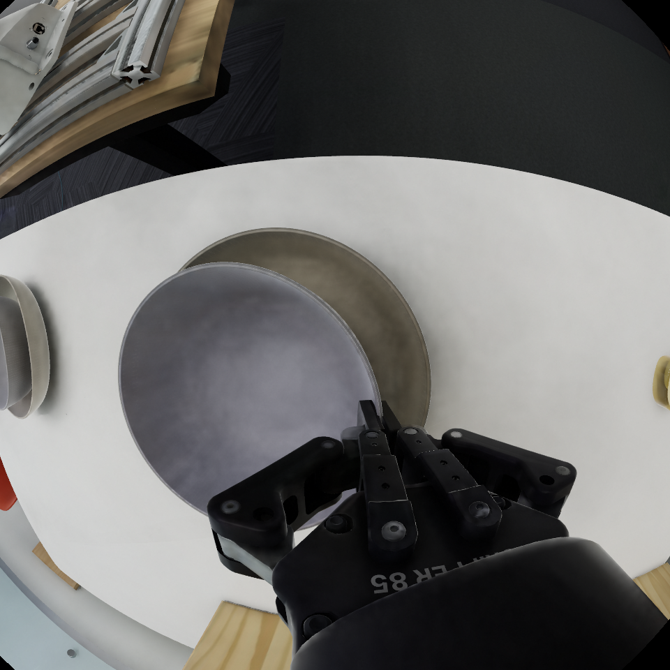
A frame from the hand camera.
### In the wrist cam, what up/down offset separates the end effector's pointing axis from the large shallow beige bowl at column 22, row 295 (millimetres)? Just the number. Use signs: + is down.
-77

### How far across, left or right, is the large shallow beige bowl at column 22, row 295 from the jaws (millimetres)? Just the number. Count right as positive.
-415

### What's the approach distance from the fingertips to the large shallow beige bowl at column 22, row 295 (millimetres)? Just the number.
130

